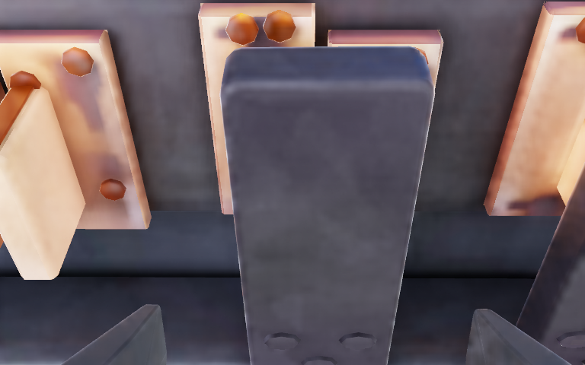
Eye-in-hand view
What's the approach-axis offset to the point at [295, 316] from the fingertips?
Close to 1.6 centimeters.

The point at [59, 189] within 12 centimeters of the fingers' ends? (yes/no)
yes

L/R offset to the point at [97, 87] from the tips?
My estimate is 4.7 centimeters to the left.

Is the gripper pointing at the point at [295, 316] tightly enough, meaning within 2.4 centimeters? (yes/no)
yes

What's the range from the camera to the point at [97, 87]?
Estimated at 12.7 centimeters.

According to the camera on the gripper, do we move up or down to point at the point at [97, 87]?
Up in the wrist-cam view.

